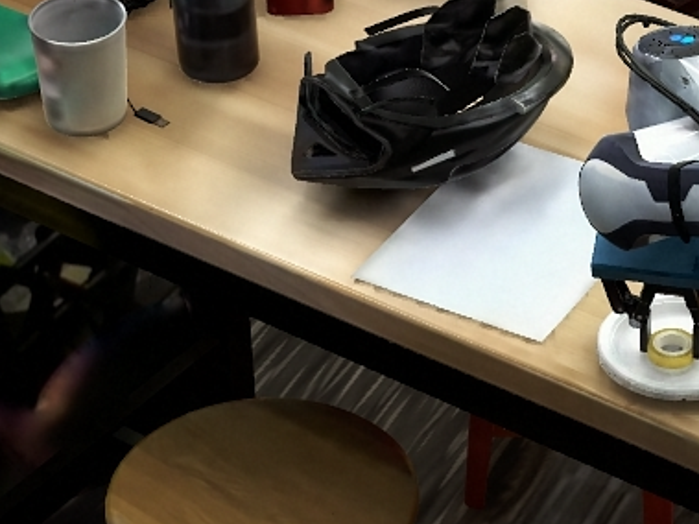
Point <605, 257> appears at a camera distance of 10 ft.
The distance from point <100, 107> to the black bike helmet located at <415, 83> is 1 ft.
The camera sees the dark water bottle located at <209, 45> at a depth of 12 ft.
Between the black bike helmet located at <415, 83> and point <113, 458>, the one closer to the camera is the black bike helmet located at <415, 83>.
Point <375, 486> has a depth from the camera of 12 ft.
